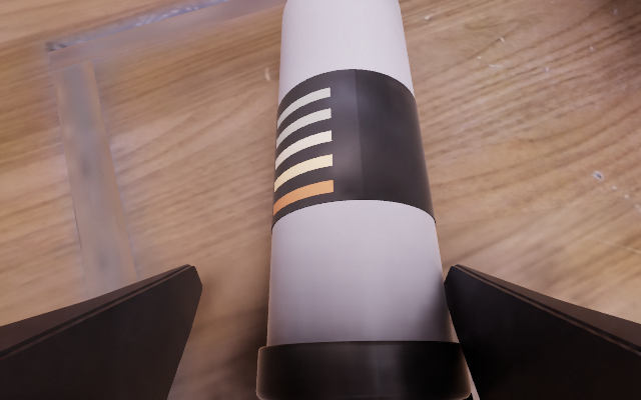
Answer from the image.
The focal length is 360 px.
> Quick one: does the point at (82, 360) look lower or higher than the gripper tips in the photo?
Lower
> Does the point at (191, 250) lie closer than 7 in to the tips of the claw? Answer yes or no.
Yes
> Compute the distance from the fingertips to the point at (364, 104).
2.3 in
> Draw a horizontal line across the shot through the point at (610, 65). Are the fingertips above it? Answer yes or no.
No
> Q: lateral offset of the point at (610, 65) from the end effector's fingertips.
6.6 in to the right
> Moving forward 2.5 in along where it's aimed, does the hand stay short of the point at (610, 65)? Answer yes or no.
Yes
